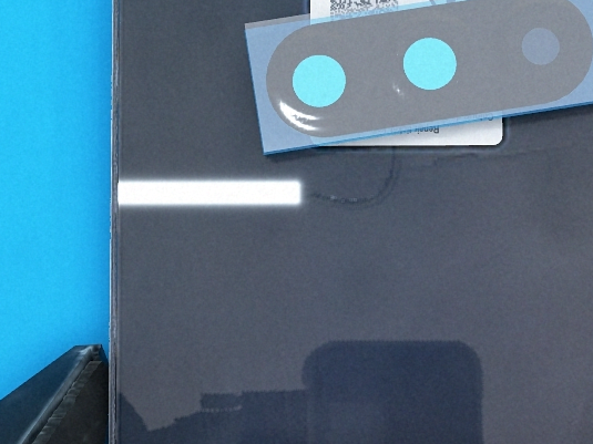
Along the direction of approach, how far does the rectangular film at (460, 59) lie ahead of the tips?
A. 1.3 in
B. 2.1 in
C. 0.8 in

C

